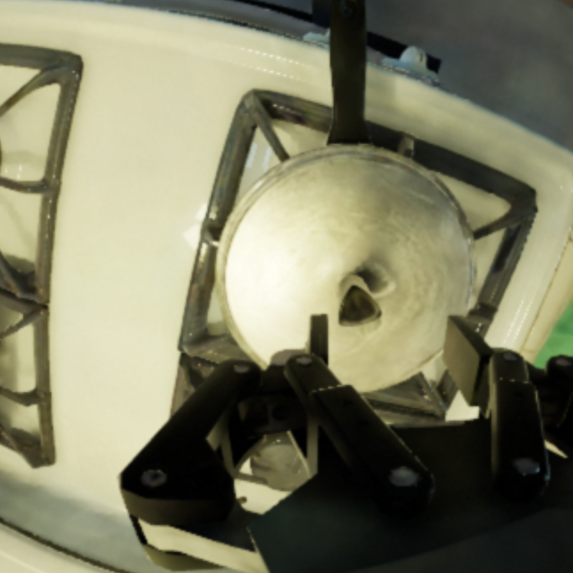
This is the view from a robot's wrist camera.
Not the pixel distance, the real one: how far is the pot at 353,96 from the burner grate at 52,71? Approximately 24.1 cm
Which lies at the greater depth: the pot at 353,96 or the burner grate at 52,71? The burner grate
depth from camera for the spot at pixel 199,309 Approximately 35.0 cm
